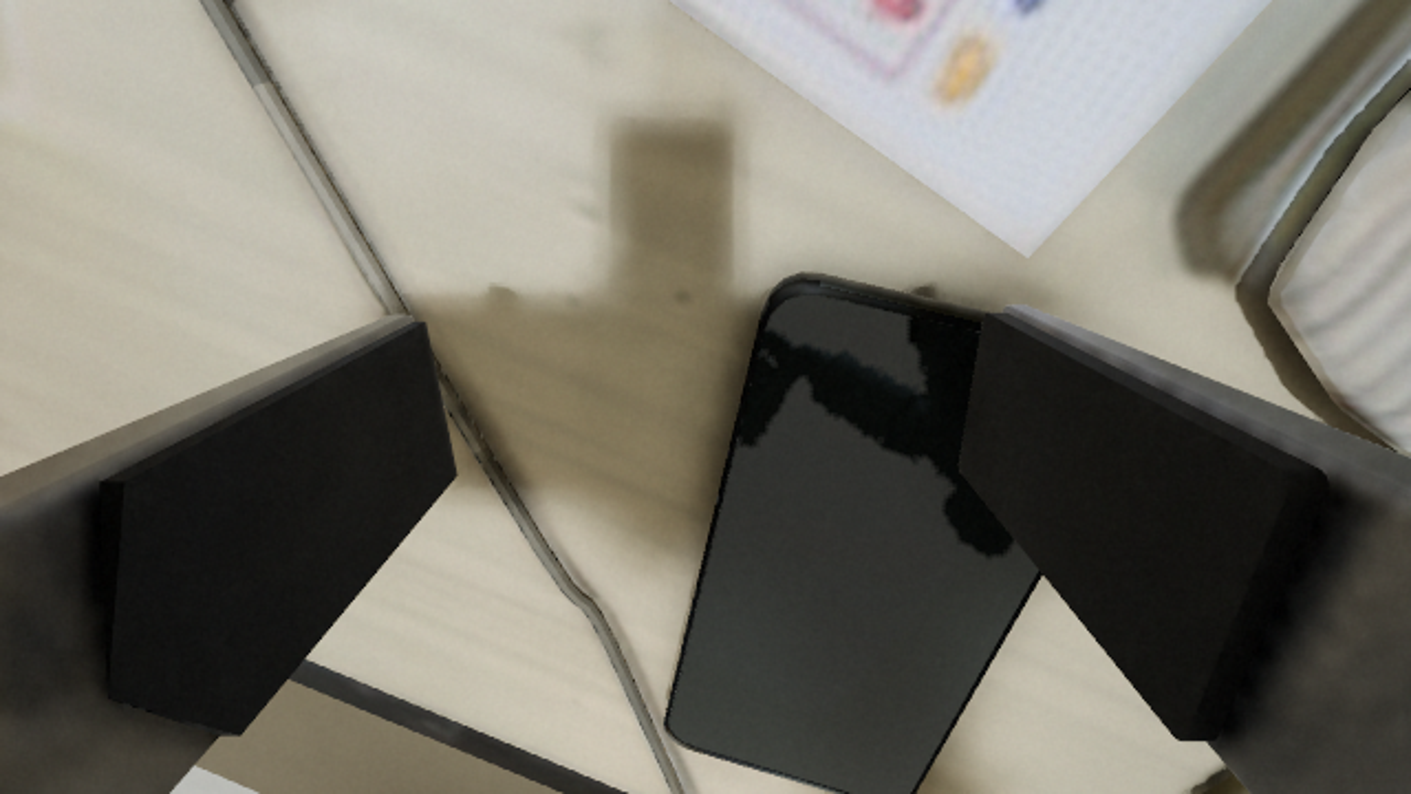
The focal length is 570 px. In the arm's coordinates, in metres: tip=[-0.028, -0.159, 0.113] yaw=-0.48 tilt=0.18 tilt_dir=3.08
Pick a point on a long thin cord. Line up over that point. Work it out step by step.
Long thin cord: pixel (248, 65)
Going straight down, the gripper lands at: (739, 313)
Gap right in the image ~ -0.109 m
Gap up in the image ~ 0.055 m
Image right, in the arm's axes = (cos(yaw), sin(yaw)) = (cos(-0.48), sin(-0.48)) = (0.887, -0.462)
Image up, in the arm's axes = (-sin(yaw), cos(yaw)) = (0.462, 0.887)
Move = gap right * image right + gap up * image up = -0.109 * (0.887, -0.462) + 0.055 * (0.462, 0.887) = (-0.071, 0.099) m
Target = tip + move = (-0.028, -0.159) + (-0.071, 0.099) = (-0.099, -0.060) m
Length of the move = sqrt((-0.071)**2 + 0.099**2) = 0.122 m
Lined up before moving (within 0.02 m)? 0.122 >= 0.02, so no
